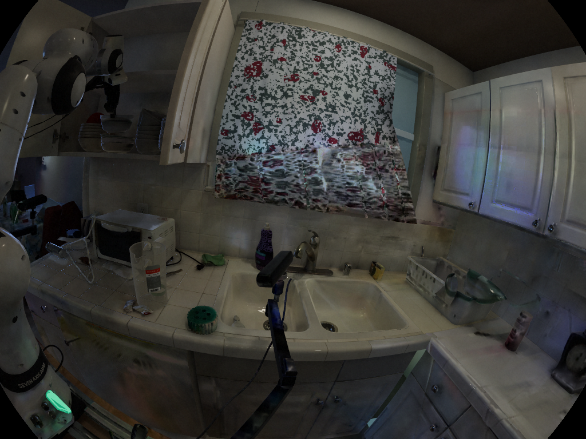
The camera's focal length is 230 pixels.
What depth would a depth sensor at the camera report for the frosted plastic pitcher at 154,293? Approximately 62.8 centimeters.
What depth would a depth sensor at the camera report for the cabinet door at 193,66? Approximately 45.7 centimeters.
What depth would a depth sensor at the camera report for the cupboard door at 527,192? Approximately 58.5 centimeters.
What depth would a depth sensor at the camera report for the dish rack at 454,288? Approximately 80.1 centimeters.
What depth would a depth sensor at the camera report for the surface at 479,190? Approximately 86.7 centimeters.
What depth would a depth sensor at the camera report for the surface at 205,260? Approximately 104.7 centimeters.
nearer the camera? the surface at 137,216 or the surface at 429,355 The surface at 429,355 sits closer.
